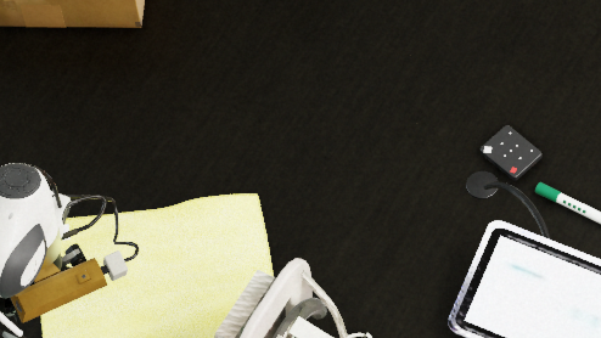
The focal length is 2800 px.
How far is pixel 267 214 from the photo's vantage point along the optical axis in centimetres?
449.6

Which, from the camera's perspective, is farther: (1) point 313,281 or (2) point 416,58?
(2) point 416,58

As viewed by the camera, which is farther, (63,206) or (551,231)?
(551,231)

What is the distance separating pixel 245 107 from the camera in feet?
15.137

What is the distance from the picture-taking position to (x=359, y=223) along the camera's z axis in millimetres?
4474

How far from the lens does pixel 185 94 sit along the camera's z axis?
4.638 meters

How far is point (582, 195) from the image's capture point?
14.666 ft

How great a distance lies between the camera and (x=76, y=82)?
4.668 metres

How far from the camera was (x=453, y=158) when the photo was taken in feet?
14.853

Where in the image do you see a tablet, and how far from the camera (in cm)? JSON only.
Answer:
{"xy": [557, 292], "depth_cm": 428.5}

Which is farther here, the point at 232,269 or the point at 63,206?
the point at 232,269

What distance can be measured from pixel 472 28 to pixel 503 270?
52.6cm

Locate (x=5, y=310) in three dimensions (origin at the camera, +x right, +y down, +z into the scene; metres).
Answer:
(-0.429, 0.206, 4.070)

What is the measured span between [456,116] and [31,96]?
71.0cm

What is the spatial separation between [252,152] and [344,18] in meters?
0.303

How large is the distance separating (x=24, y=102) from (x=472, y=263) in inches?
32.86

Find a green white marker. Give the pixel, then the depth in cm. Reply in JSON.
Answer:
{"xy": [560, 200], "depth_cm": 445.0}

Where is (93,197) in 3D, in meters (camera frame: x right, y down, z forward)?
(-0.299, 0.041, 4.029)

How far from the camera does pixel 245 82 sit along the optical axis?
4.642m
